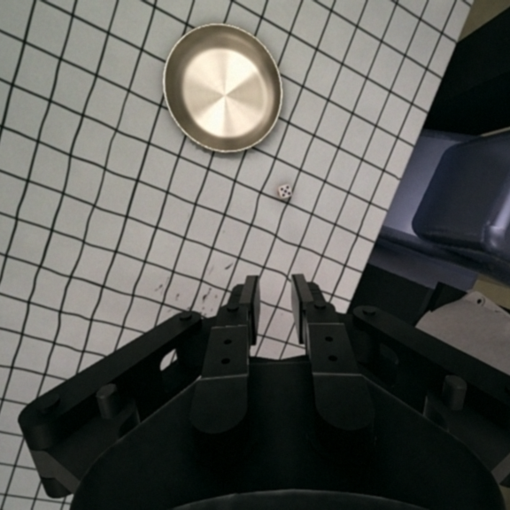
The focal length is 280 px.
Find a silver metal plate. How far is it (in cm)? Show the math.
Position in the image: (214, 104)
Edges: (163, 87), (282, 87)
Size in the image = 282 - 163 = 119 px
True size: about 13.7 cm
Distance from the camera = focal length * true size / size in the image = 280 * 13.7 / 119 = 32.2 cm
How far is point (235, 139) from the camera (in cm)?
34.3
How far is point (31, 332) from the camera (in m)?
0.35
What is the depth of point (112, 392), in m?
0.07
